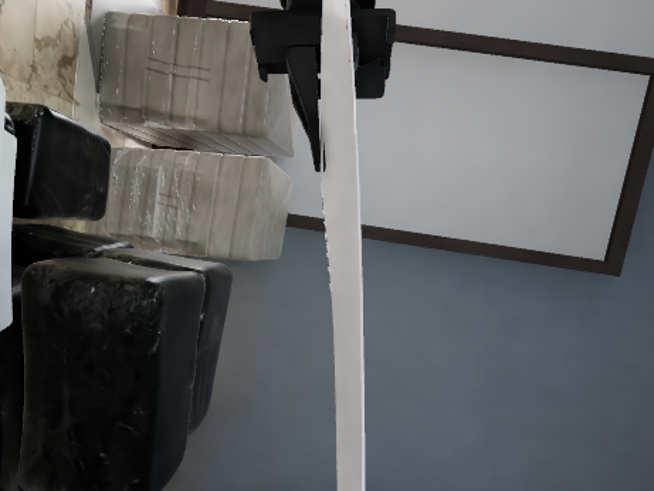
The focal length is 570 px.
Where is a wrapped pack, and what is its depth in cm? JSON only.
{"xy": [94, 381], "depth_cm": 84.7}
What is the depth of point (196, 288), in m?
1.00
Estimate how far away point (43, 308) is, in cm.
84.8
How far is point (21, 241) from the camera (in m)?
1.18
